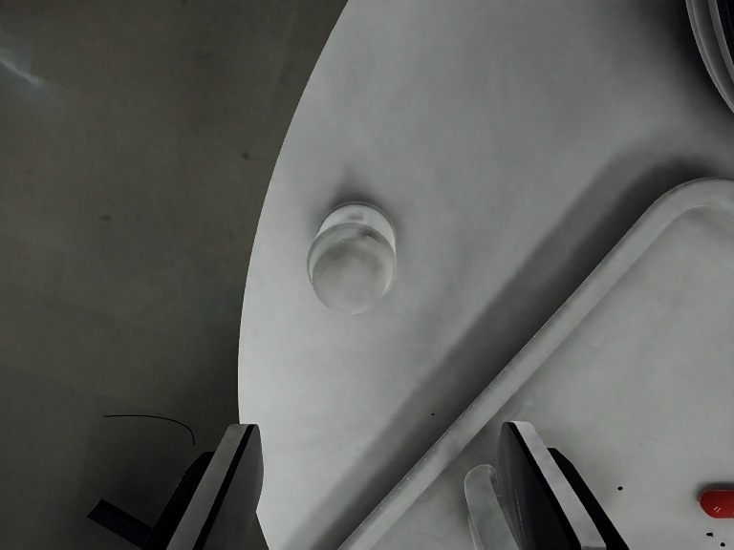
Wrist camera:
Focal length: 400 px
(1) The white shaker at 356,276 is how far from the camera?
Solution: 15.0 centimeters
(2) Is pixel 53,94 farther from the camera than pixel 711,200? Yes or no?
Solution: Yes
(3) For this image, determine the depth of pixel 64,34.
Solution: 83.7 centimeters
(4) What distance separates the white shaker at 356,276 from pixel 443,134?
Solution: 9.8 centimeters
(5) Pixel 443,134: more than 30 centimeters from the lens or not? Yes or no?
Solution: No
